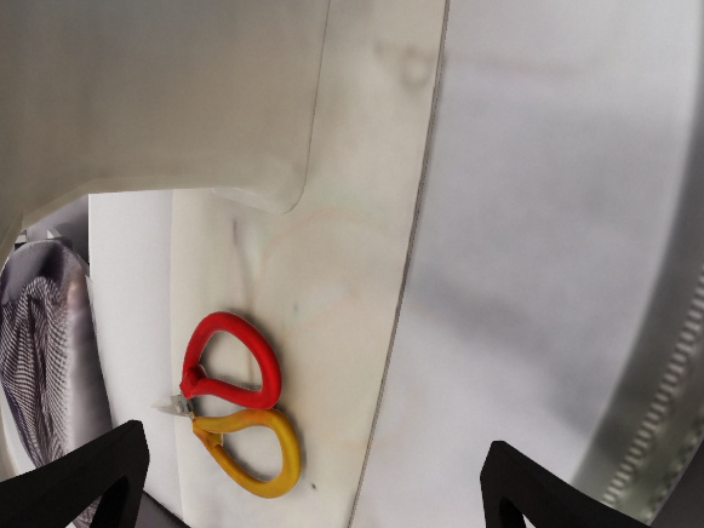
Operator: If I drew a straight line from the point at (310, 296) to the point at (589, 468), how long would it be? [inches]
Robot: Close to 5 in.
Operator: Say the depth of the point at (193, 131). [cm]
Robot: It's 14 cm away.
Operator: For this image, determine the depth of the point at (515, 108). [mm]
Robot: Roughly 123 mm.
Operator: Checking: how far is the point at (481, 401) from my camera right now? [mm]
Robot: It's 142 mm away.
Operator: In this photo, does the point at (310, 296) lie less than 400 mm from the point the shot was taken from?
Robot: yes
